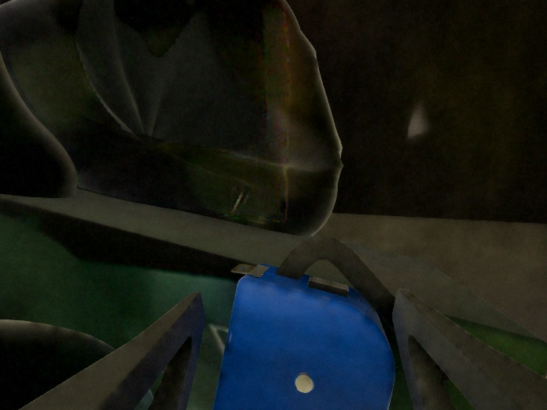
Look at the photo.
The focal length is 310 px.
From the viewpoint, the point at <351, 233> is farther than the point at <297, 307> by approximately 19 cm.
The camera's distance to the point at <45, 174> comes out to 19 cm.
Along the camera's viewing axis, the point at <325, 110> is 20 cm out.
